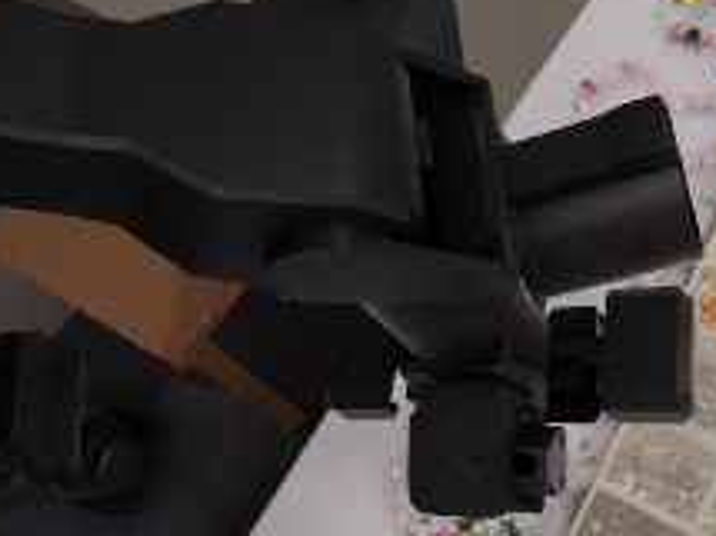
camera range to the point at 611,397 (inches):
11.9
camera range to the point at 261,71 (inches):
7.9
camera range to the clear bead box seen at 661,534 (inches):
15.1
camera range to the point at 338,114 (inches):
7.8
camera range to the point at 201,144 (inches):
7.4
